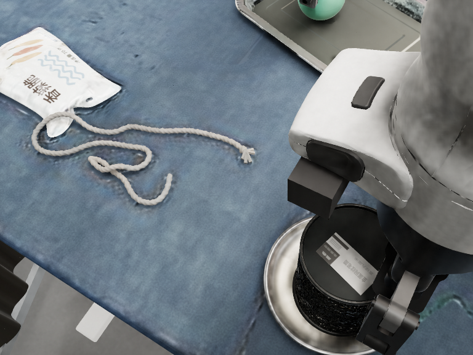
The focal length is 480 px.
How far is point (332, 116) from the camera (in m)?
0.229
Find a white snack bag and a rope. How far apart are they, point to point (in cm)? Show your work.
White snack bag: at (29, 66), depth ≈ 60.4 cm
Rope: at (183, 130), depth ≈ 55.6 cm
Difference in the image plane ≈ 21.7 cm
Depth difference = 60.4 - 55.6 = 4.8 cm
Distance = sqrt(difference in the image plane^2 + depth difference^2) = sqrt(21.7^2 + 4.8^2) = 22.2 cm
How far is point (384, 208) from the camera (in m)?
0.261
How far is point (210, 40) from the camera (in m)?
0.635
